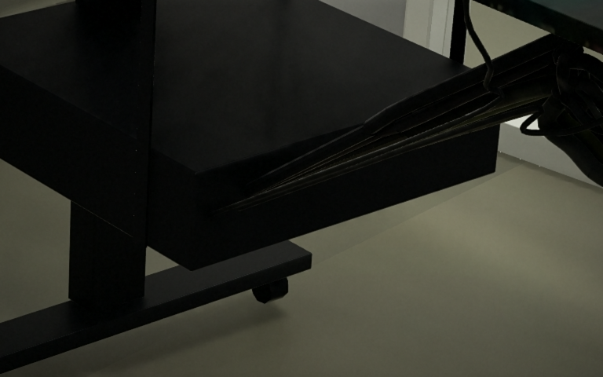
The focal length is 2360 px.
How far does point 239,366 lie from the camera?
2932 millimetres

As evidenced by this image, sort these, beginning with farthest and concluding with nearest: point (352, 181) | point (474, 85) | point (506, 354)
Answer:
point (506, 354) > point (352, 181) > point (474, 85)

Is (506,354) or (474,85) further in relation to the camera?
(506,354)

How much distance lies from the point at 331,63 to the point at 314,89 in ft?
0.267

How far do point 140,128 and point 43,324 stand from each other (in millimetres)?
539

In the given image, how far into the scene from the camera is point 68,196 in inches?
98.53

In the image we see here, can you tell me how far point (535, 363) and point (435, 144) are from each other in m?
0.545

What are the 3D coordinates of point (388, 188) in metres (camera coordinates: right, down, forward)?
(0.093, 0.000, 2.525)

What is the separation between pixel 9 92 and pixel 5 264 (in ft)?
2.098

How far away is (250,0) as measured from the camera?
2.782m

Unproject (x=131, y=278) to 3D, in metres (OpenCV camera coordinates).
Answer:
(-0.208, 0.110, 2.889)

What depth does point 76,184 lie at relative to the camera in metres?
2.486

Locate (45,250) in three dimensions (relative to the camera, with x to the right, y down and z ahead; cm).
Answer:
(-34.5, 8.4, 319.0)

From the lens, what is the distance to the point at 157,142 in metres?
2.386

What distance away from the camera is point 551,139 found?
2018mm

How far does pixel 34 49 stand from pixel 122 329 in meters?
0.435

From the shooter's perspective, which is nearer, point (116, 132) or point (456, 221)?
point (116, 132)

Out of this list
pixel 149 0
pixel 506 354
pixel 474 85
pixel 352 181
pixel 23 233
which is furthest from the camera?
pixel 23 233

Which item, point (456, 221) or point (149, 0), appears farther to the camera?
point (456, 221)

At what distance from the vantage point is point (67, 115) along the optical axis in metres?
2.468

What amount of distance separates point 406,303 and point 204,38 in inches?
24.37

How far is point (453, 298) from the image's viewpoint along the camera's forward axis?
315.1cm

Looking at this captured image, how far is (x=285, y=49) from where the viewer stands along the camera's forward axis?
264.5 cm
